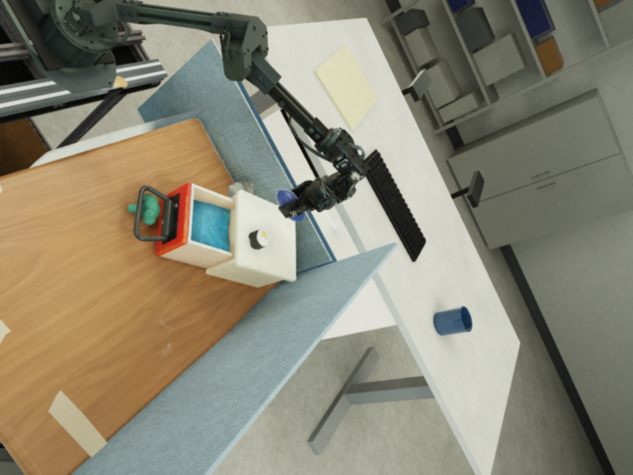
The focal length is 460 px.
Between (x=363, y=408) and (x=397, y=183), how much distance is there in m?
1.202

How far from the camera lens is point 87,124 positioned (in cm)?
112.6

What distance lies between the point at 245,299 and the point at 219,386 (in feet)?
1.004

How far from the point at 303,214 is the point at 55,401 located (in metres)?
0.501

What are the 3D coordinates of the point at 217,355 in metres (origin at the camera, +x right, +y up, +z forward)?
(-0.172, -0.205, 0.794)

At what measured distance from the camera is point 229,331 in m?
0.898

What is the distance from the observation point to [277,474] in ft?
5.643

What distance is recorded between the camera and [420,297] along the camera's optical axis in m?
1.437

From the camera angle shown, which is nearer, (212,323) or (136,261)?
(136,261)

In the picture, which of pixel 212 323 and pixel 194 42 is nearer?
pixel 212 323

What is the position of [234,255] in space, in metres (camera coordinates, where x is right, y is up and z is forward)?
(-0.149, -0.032, 0.833)

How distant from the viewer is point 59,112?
1482 mm

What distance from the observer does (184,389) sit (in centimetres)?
72.0

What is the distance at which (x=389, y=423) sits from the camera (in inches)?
91.75

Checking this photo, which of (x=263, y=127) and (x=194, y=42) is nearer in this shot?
(x=263, y=127)

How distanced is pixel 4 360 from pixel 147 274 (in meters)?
0.246

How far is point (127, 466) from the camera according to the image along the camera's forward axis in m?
0.565
